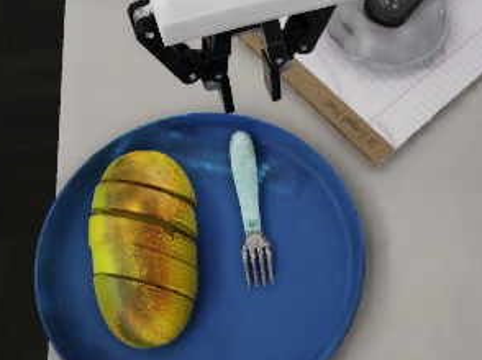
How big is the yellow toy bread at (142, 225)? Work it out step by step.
Physical size ≈ 15.4 cm
Endpoints: (142, 150), (142, 348)
Apparent size = 348 − 150 = 198 px
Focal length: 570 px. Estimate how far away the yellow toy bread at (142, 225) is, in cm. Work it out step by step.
Depth = focal length × physical size / apparent size = 570 × 15.4 / 198 = 44.3 cm
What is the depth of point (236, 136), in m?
0.486
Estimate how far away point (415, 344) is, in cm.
44.2
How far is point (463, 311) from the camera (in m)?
0.457
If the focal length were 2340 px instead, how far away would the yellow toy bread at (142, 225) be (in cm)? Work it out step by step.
Depth = focal length × physical size / apparent size = 2340 × 15.4 / 198 = 182.0 cm
